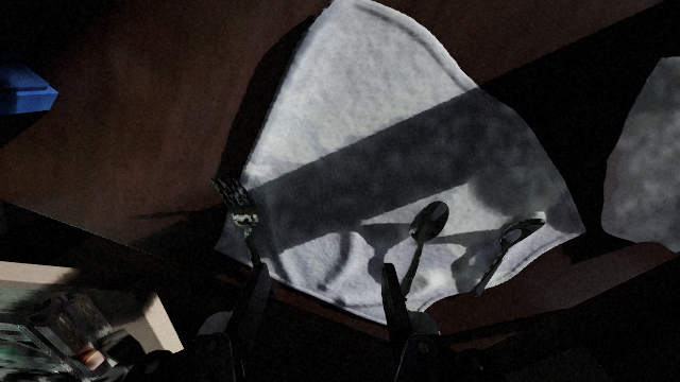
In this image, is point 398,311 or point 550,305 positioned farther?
point 550,305

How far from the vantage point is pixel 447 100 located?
5.87 inches

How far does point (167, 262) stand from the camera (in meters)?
1.338

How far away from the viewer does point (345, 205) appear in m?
0.196

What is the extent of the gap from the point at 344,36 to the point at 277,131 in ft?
0.257

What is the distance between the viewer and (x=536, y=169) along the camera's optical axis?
17.2 cm

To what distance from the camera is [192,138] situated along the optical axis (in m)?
0.168

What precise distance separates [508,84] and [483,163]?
60mm

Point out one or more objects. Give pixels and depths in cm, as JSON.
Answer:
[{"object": "silver utensil", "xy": [238, 212], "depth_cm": 19.8}, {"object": "spoon", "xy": [436, 220], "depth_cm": 19.6}]

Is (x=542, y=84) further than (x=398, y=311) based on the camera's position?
Yes

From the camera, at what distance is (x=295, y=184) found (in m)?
0.185

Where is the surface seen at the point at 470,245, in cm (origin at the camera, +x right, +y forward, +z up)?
(13.9, 21.9, -5.9)

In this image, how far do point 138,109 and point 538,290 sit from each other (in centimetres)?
45.7

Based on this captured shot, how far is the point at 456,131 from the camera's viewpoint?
0.525 ft

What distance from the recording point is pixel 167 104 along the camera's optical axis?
0.155 metres

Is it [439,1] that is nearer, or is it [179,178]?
[439,1]

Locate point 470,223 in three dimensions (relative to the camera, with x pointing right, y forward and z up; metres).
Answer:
(0.130, 0.205, -0.032)

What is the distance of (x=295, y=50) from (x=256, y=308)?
15.5cm
